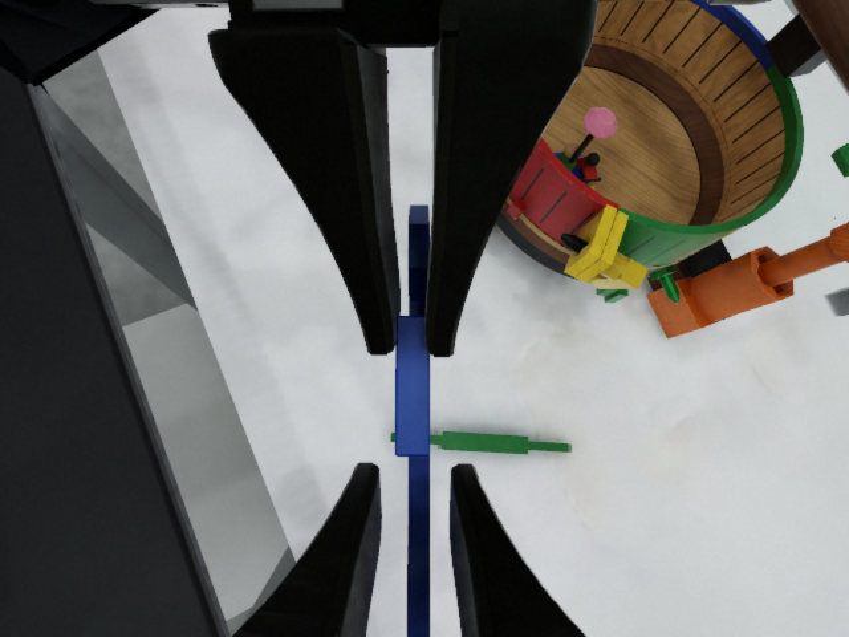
**Is the gripper to the left of the orange rod in the image?
[A] Yes
[B] No**
A

**Tell me the up/down offset of the orange rod relative to the end effector's line of sight in the wrist image.
[A] down by 2.3 centimetres
[B] up by 2.3 centimetres**
B

**I'm aiming for the green-rimmed curved panel at (x=763, y=150): left or right from here?
[A] right
[B] left**
A

**Which way should I jog the tool to line it up with the spot at pixel (x=763, y=289), left or right?
[A] right
[B] left**
A

